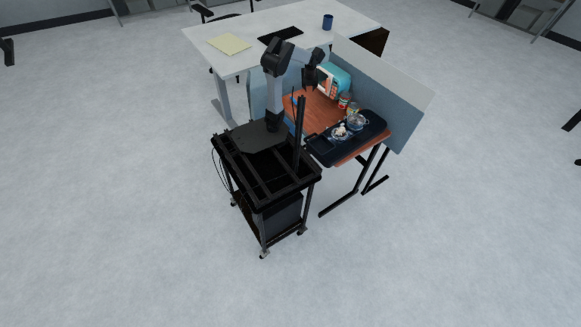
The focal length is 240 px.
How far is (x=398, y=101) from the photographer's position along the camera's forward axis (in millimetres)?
1223

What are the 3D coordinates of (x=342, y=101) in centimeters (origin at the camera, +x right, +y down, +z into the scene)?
(30.1, -36.2, 139.2)

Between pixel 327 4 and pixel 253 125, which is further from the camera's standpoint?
pixel 327 4

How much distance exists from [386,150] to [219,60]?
4.101ft

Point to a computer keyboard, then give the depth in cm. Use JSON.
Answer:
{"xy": [265, 38], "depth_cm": 180.7}

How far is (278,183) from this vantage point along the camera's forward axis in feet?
3.549

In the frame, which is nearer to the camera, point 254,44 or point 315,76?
point 315,76

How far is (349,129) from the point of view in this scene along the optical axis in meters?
1.271

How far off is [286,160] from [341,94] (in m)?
0.556

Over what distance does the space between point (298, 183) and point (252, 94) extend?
27.26 inches

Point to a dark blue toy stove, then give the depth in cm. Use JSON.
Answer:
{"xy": [324, 151], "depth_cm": 121.2}

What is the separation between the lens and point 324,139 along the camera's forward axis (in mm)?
1245

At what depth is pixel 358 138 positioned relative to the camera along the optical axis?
1.231 meters

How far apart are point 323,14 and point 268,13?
49.7 cm

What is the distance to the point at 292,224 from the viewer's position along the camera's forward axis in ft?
5.015

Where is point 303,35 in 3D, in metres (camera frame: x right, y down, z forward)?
(0.105, -1.020, 1.907)

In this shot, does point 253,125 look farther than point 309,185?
Yes

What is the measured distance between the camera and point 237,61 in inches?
64.51

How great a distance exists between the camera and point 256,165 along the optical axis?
3.733 feet
